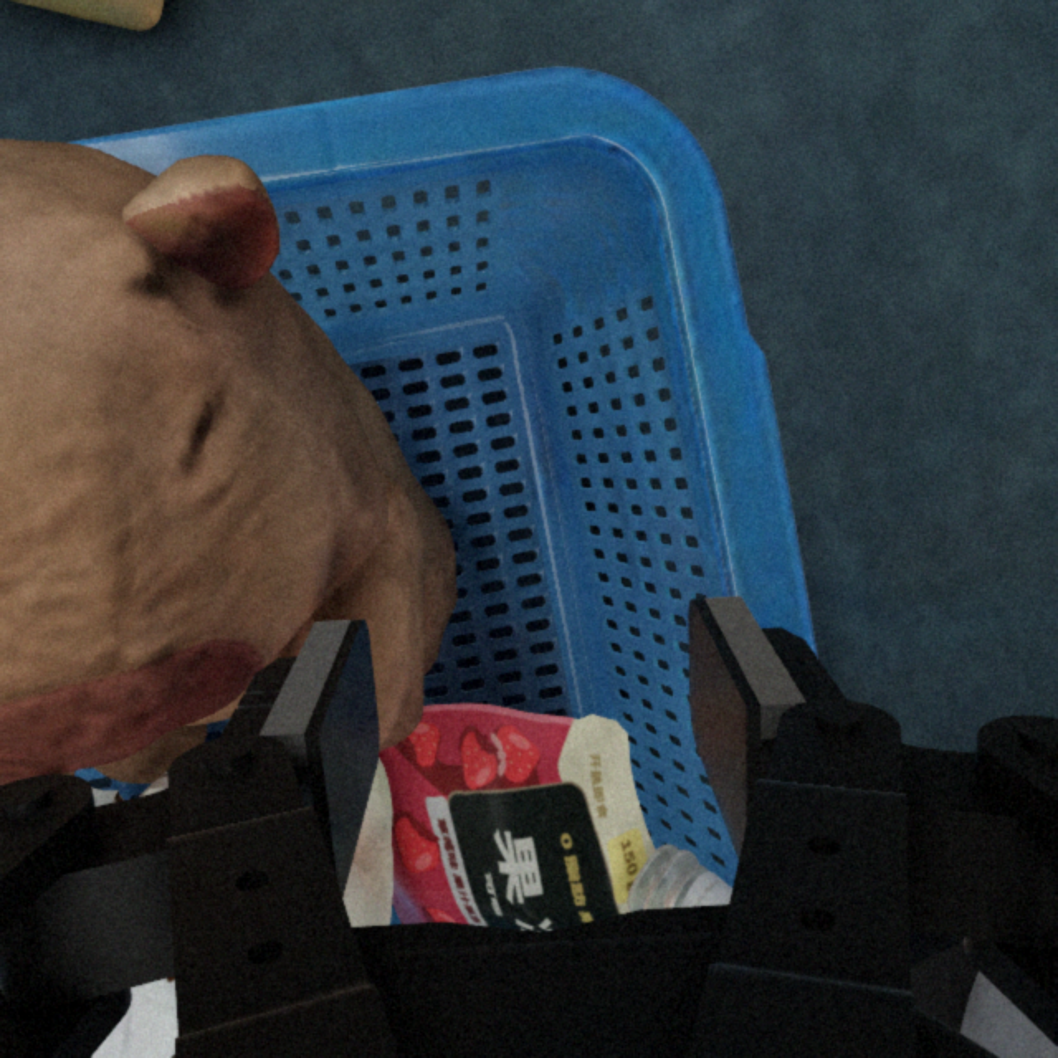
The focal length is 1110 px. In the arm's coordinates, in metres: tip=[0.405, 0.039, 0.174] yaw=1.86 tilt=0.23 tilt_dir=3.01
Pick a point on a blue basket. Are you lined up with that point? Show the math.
Blue basket: pixel (622, 214)
Where the gripper would land: (467, 549)
Offset right in the picture ~ 0.039 m
Offset up in the picture ~ 0.085 m
Picture right, in the arm's axes = (cos(yaw), sin(yaw)) = (cos(1.86), sin(1.86)) = (-0.285, 0.958)
Picture up, in the arm's axes = (-sin(yaw), cos(yaw)) = (-0.958, -0.285)
Move = offset right * picture right + offset up * picture up = 0.039 * (-0.285, 0.958) + 0.085 * (-0.958, -0.285) = (-0.093, 0.013) m
Goal = tip + move = (0.405, 0.039) + (-0.093, 0.013) = (0.312, 0.052) m
Length of the move = sqrt((-0.093)**2 + 0.013**2) = 0.094 m
Lined up (within 0.02 m)? 0.094 >= 0.02, so no
